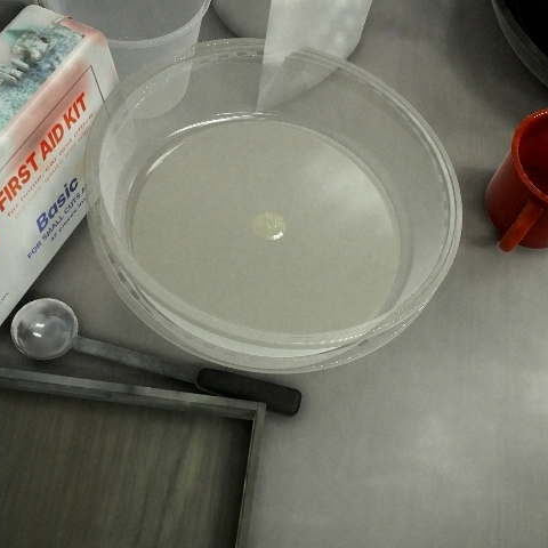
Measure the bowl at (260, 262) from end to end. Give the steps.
Actual size ≈ 25.8 cm
Endpoints: (142, 65), (400, 322)
Size in the image = √((400 - 142)² + (322 - 65)²) = 364 px
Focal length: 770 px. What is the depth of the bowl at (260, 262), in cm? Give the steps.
Depth = focal length · actual size / size in the image = 770 · 25.8 / 364 = 54.6 cm
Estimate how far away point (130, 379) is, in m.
0.54
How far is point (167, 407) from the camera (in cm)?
52.3
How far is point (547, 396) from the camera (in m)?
0.59
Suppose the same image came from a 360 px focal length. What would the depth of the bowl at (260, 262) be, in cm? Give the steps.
Depth = focal length · actual size / size in the image = 360 · 25.8 / 364 = 25.5 cm
